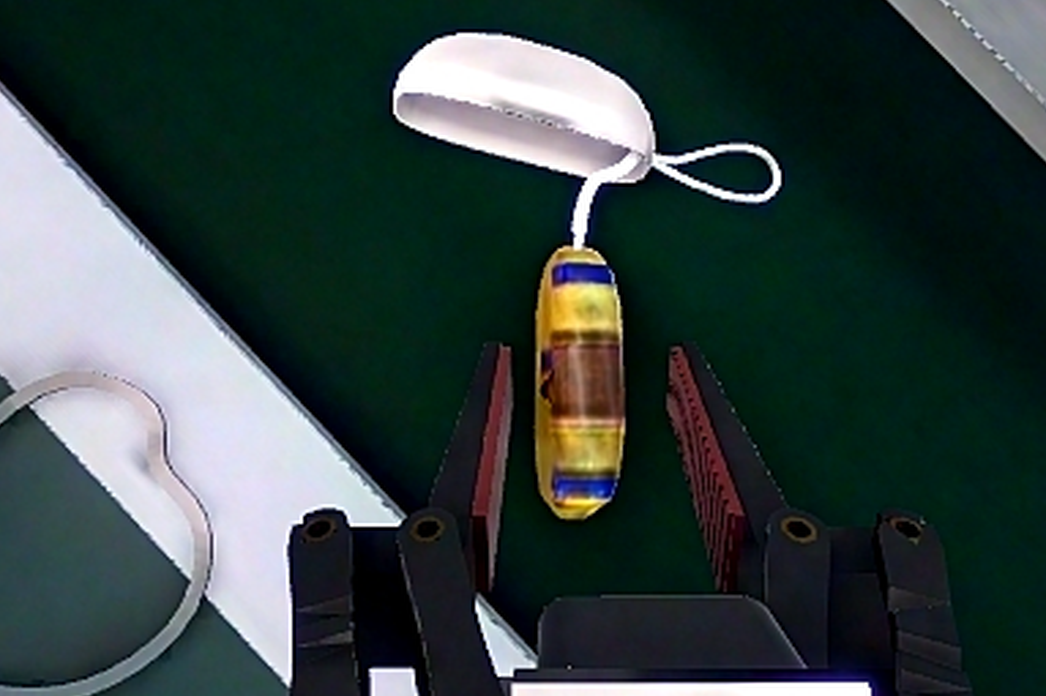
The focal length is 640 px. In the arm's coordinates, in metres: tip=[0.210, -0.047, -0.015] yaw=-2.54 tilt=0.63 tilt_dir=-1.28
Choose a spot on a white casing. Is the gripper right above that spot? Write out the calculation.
White casing: pixel (577, 102)
Where the gripper would land: (564, 381)
Error right in the image ~ -0.002 m
Error up in the image ~ 0.092 m
Image right, in the arm's axes = (cos(yaw), sin(yaw)) = (cos(-2.54), sin(-2.54)) = (-0.824, -0.566)
Image up, in the arm's axes = (-sin(yaw), cos(yaw)) = (0.566, -0.824)
Move = error right * image right + error up * image up = -0.002 * (-0.824, -0.566) + 0.092 * (0.566, -0.824) = (0.054, -0.075) m
Target = tip + move = (0.210, -0.047) + (0.054, -0.075) = (0.264, -0.122) m
Distance to move = sqrt(0.054**2 + (-0.075)**2) = 0.092 m
Lined up (within 0.02 m)? 0.092 >= 0.02, so no
